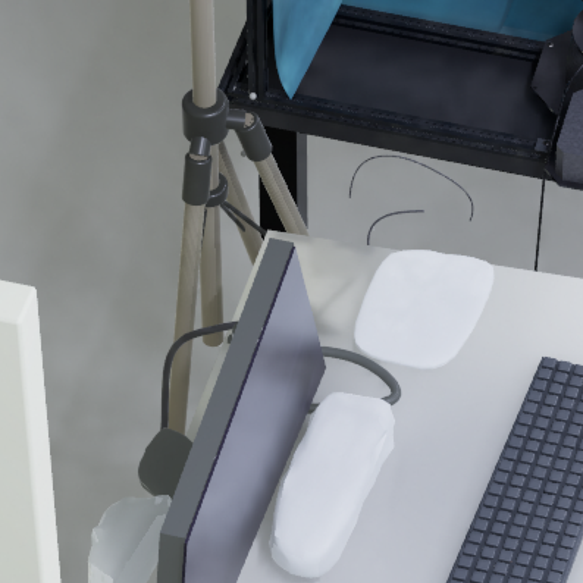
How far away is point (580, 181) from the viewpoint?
445.4 centimetres

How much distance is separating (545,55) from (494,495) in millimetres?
671

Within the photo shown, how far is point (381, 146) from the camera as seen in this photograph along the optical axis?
4.590 metres

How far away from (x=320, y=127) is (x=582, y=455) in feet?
1.999

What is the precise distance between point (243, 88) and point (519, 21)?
0.366m

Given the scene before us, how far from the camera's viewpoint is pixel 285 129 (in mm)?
4681

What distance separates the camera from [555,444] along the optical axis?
423.1 cm

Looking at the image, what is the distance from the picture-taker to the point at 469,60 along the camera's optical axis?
4.656 m

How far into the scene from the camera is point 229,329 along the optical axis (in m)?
4.330

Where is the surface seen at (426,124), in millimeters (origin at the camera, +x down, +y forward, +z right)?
(-201, 4557, 162)

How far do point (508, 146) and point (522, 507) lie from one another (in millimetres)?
546

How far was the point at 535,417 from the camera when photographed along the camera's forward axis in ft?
13.980

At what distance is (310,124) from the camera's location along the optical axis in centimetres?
459.6

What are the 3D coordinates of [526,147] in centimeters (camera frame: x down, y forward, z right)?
(-17.1, 452.2, 28.0)
